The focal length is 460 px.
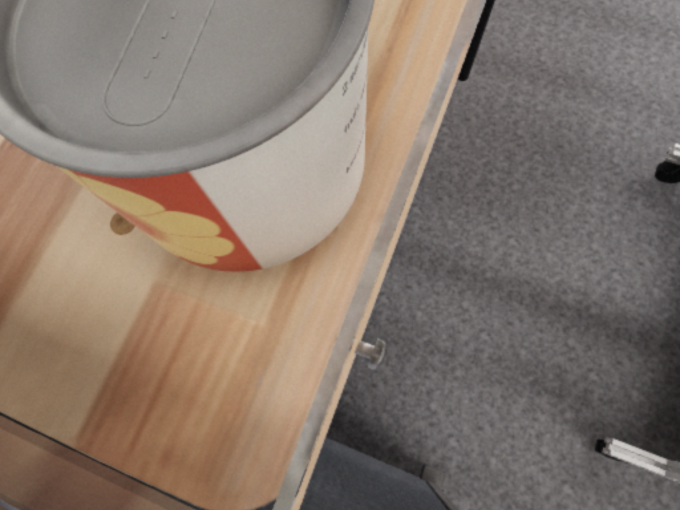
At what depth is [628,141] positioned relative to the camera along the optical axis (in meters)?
0.781

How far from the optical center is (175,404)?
0.344 ft

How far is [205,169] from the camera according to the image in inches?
2.52

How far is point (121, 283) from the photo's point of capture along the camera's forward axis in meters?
0.114

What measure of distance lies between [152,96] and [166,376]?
0.214ft

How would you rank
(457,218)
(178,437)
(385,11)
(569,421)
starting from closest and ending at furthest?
(178,437)
(385,11)
(569,421)
(457,218)

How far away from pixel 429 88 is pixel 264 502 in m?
0.111

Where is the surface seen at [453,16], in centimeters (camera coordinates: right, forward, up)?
(3.3, 13.4, 6.9)

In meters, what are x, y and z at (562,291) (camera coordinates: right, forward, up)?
(0.340, 0.712, -0.056)

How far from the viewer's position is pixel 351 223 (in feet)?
0.382

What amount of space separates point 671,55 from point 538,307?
532 millimetres

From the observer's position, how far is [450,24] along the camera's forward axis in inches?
5.24

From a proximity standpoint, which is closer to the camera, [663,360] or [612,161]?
[663,360]

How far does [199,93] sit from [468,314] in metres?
0.681

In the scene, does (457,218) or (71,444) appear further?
(457,218)

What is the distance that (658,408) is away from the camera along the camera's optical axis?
2.161ft

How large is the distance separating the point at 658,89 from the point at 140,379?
97.3 cm

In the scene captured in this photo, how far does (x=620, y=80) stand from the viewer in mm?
816

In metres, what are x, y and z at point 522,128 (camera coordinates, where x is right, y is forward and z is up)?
(0.313, 0.796, 0.218)

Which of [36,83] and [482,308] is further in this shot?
[482,308]

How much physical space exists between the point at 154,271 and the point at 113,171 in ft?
0.193

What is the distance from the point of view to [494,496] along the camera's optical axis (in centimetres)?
63.3

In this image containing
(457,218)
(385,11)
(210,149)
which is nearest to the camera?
(210,149)
